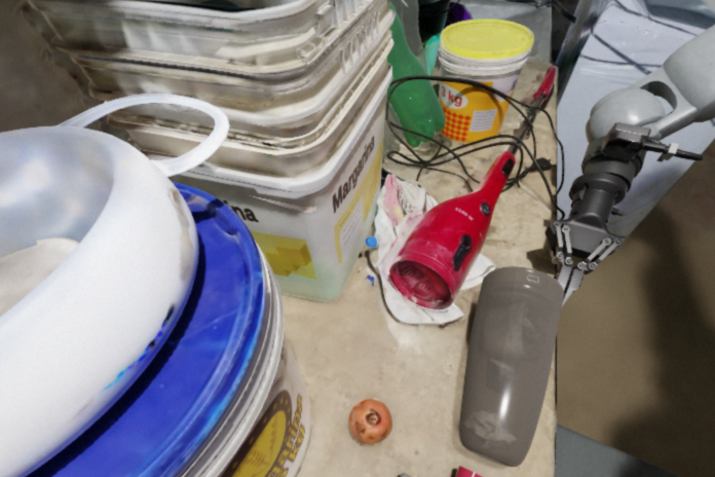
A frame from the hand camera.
How wide is the round orange-brown produce, for grasping purposes? (in inches)
Somewhere near 2.0 inches.
nearer the camera? the white container seen at column 138, row 231 or the round orange-brown produce
the white container
Along whichever side is longest, how long is the clear grey dust canister? (in inches)
Around 8.9 inches, longest side.
